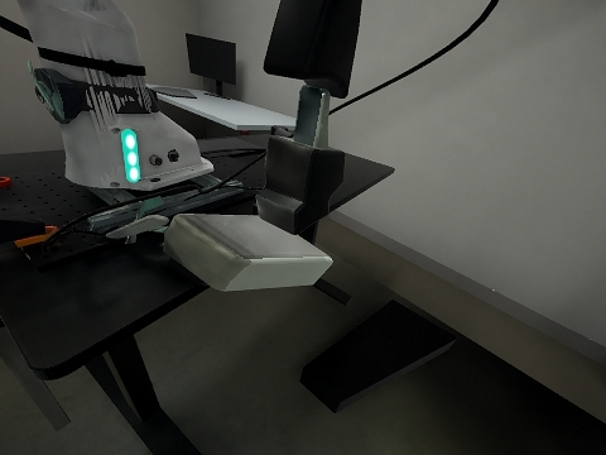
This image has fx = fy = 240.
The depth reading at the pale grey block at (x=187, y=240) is 25.6 centimetres.
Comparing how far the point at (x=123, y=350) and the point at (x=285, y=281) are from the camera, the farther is the point at (x=123, y=350).
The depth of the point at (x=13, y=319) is 23.8 centimetres.
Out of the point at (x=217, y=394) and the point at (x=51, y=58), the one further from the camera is the point at (x=217, y=394).
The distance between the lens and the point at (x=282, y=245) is 24.8 centimetres.
